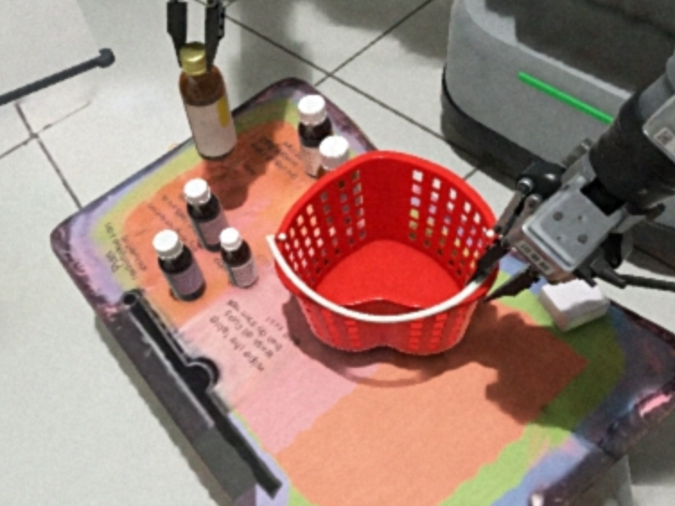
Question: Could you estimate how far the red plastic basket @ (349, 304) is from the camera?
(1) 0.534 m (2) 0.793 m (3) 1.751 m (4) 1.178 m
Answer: 1

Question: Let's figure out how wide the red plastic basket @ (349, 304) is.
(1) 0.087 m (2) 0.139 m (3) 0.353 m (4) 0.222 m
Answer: 4

